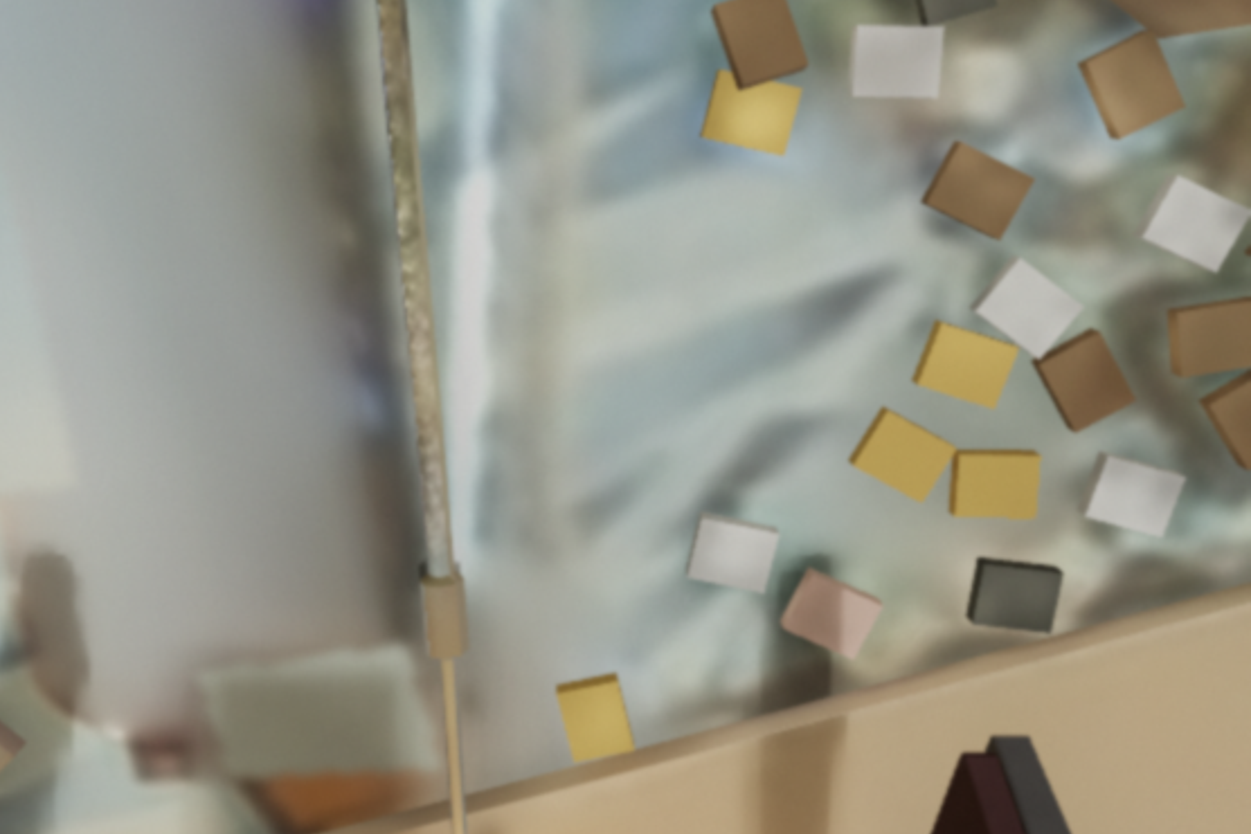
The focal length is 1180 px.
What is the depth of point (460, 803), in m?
0.16
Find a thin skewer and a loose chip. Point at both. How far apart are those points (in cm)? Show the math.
Thin skewer: at (430, 448), depth: about 15.5 cm
Loose chip: at (997, 486), depth: about 15.8 cm
Gap in the image plane: about 7.5 cm
Depth gap = 15.8 - 15.5 = 0.3 cm
Straight-line distance = sqrt(gap in the image plane^2 + depth gap^2) = sqrt(7.5^2 + 0.3^2) = 7.5 cm
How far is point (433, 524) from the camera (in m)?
0.16
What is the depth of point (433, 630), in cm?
15.8
